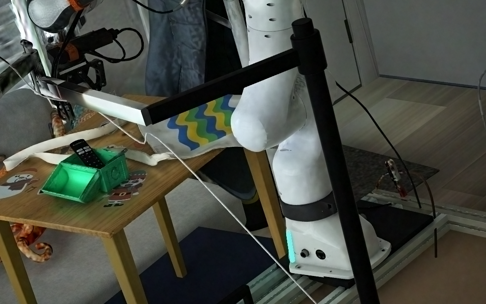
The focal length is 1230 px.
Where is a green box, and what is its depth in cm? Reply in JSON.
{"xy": [75, 186], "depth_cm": 272.8}
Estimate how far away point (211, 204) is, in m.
3.71
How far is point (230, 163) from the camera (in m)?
3.47
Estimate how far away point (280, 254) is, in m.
3.05
